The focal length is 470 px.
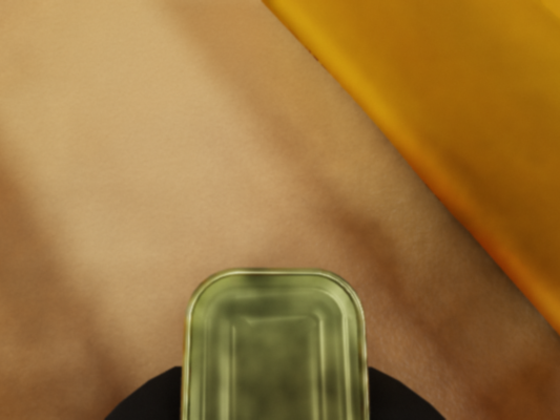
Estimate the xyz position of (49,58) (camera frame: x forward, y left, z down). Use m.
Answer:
(0.258, 0.129, -0.085)

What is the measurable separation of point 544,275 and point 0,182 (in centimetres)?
26.0

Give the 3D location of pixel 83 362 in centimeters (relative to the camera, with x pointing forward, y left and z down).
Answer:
(20.7, 8.8, 6.9)

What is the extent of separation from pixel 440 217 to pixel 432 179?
0.020 m

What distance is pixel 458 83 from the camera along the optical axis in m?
0.180

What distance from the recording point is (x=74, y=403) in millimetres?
201

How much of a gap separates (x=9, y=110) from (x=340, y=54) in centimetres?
17.8

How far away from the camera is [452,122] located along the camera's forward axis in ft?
0.642

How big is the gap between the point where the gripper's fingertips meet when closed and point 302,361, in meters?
0.042

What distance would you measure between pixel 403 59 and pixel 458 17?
0.038 meters

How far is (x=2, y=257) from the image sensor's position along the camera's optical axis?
0.221m

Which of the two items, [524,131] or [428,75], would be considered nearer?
[524,131]

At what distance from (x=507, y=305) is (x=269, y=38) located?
0.610 ft

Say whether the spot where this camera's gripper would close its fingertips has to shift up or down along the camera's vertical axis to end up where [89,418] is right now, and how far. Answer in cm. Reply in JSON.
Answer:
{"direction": "down", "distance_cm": 3.1}

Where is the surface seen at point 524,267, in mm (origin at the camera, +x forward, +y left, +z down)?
(208, -107, 25)

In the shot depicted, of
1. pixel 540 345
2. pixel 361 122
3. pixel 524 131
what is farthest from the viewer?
pixel 361 122

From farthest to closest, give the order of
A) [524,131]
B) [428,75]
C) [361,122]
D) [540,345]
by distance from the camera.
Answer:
[361,122]
[540,345]
[428,75]
[524,131]

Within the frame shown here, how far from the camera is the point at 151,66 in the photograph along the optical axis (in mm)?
258

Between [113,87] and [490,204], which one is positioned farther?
[113,87]

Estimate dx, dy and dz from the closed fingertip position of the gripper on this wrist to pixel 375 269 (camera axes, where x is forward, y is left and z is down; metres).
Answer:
(0.044, -0.048, -0.031)

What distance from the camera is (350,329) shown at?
14.4 cm

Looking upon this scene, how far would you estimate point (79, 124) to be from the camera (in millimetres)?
245

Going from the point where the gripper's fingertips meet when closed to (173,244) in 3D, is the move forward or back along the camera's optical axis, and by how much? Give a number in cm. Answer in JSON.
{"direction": "forward", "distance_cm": 4.6}

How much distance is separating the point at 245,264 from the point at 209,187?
44mm

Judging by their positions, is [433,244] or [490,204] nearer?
[490,204]

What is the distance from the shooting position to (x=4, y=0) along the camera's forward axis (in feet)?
0.884

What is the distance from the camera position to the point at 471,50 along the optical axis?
0.545 feet
